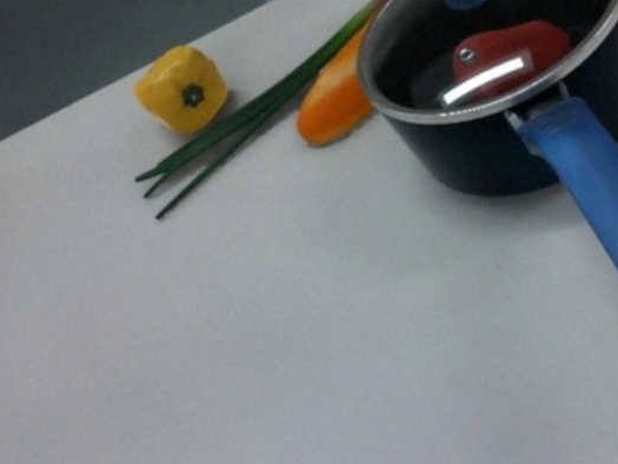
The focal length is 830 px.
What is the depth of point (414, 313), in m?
0.496
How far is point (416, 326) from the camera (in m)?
0.489
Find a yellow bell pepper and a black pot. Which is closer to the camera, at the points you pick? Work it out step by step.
Yellow bell pepper: pixel (188, 98), depth ~ 72.5 cm
Black pot: pixel (582, 156), depth ~ 37.6 cm
Depths: 37.6 < 72.5
Closer: black pot
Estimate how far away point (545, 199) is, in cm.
50.2
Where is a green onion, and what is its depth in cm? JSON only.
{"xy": [291, 81], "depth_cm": 69.3}
